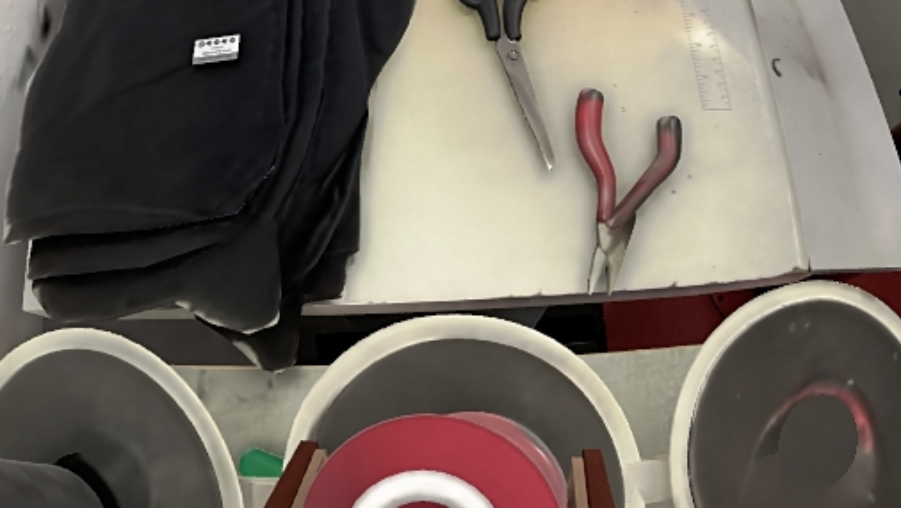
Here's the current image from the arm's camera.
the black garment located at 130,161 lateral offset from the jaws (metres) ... left by 0.21
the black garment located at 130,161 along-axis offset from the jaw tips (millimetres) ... 217
